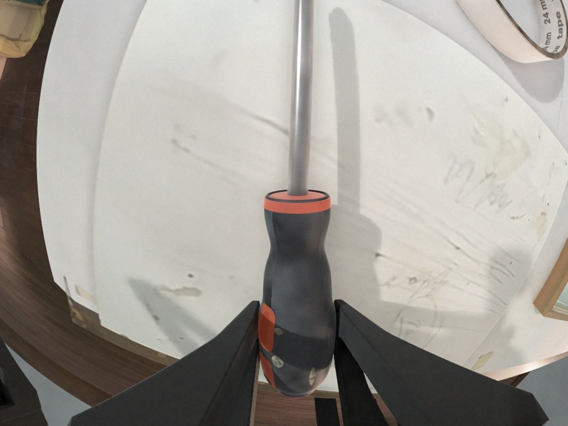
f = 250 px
- What's the camera-distance offset of the spot at pixel column 432, row 240 beyond the spot at pixel column 300, row 258?
1) 3.0 centimetres
2) 1.7 centimetres
- 1)
- Using depth, how far is the spot at pixel column 300, row 258 from the spot at pixel column 520, row 176?
1) 1.2 centimetres
2) 12.3 centimetres
3) 5.6 centimetres
4) 2.6 centimetres
- 2)
- For this image, determine the depth of the spot at pixel column 100, row 183.
1) 9.0 centimetres
2) 19.2 centimetres
3) 2.0 centimetres
4) 4.2 centimetres
- 1)
- how far the spot at pixel column 217, row 298 from the spot at pixel column 432, row 240
1) 32.0 centimetres
2) 17.9 centimetres
3) 57.1 centimetres
4) 10.1 centimetres
- 4)
- Give the depth of the spot at pixel column 520, row 176 relative to the camera.
1) 40.1 centimetres
2) 86.1 centimetres
3) 8.7 centimetres
4) 18.7 centimetres
- 3)
- How far into the scene is the spot at pixel column 358, row 75, counting from the camera?
1) 7.7 centimetres
2) 18.0 centimetres
3) 27.5 centimetres
4) 11.8 centimetres
- 1)
